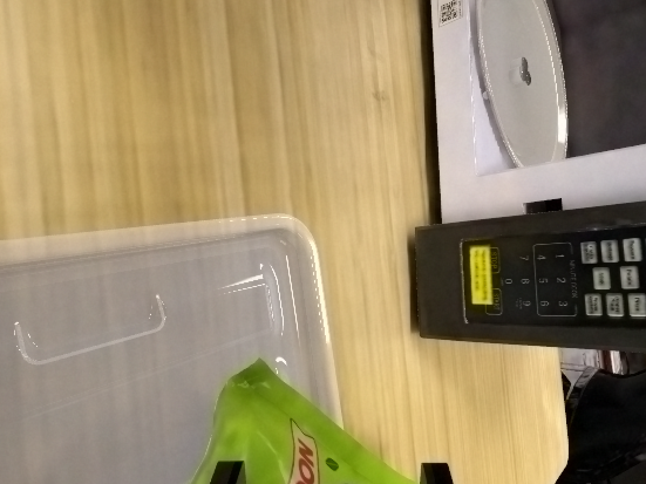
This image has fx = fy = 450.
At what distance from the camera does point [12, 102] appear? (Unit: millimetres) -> 174 millimetres
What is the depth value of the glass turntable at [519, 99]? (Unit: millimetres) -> 446 millimetres
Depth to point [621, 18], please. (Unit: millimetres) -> 517 millimetres
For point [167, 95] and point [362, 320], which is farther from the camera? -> point [362, 320]
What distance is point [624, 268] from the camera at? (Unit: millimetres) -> 250 millimetres
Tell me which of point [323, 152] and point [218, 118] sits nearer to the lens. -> point [218, 118]
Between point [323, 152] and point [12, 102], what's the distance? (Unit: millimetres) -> 168 millimetres
